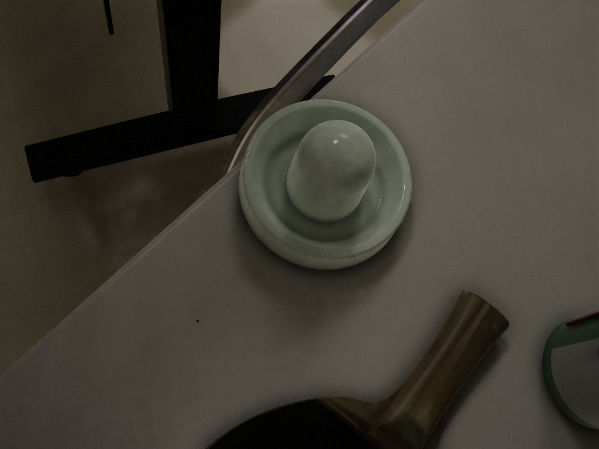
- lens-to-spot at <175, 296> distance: 358 millimetres
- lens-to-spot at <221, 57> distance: 1395 millimetres
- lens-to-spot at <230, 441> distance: 326 millimetres
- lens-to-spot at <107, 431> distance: 332 millimetres
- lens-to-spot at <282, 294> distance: 367 millimetres
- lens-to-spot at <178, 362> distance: 347 millimetres
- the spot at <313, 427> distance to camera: 333 millimetres
